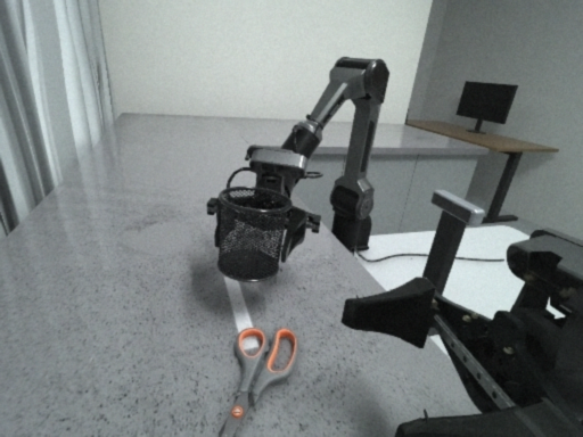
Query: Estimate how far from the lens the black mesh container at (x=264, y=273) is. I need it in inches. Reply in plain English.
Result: From the viewpoint of this photo, the black mesh container at (x=264, y=273) is 16.4 in away.
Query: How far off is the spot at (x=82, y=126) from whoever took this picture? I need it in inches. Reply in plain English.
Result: Seen from the camera, the spot at (x=82, y=126) lies at a depth of 47.1 in.
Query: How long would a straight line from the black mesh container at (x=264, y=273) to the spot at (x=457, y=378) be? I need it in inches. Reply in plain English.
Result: Between the black mesh container at (x=264, y=273) and the spot at (x=457, y=378), the distance is 10.2 in.
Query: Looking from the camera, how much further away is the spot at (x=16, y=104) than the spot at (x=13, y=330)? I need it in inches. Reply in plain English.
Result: Along the optical axis, the spot at (x=16, y=104) is offset behind the spot at (x=13, y=330) by 10.7 in.
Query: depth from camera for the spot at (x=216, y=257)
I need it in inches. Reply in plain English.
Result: The camera is separated from the spot at (x=216, y=257) by 22.3 in.
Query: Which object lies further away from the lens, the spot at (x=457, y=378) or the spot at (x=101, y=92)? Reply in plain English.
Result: Of the spot at (x=457, y=378) and the spot at (x=101, y=92), the one with the larger depth is the spot at (x=101, y=92).
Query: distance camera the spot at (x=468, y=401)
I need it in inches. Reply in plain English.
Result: Seen from the camera, the spot at (x=468, y=401) lies at a depth of 13.9 in.
